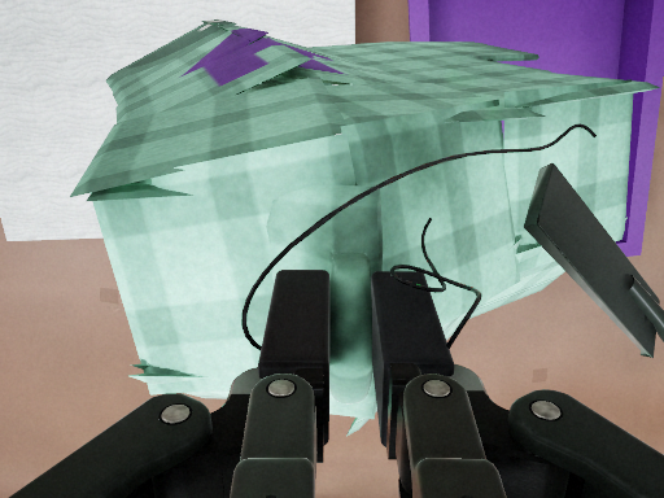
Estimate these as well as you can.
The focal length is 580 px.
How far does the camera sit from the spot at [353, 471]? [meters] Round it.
1.03m or so.
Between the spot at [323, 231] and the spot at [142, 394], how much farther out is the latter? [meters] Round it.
0.78m behind.
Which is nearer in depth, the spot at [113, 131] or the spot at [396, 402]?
The spot at [396, 402] is nearer the lens.
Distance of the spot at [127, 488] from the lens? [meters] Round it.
I'd estimate 0.09m.
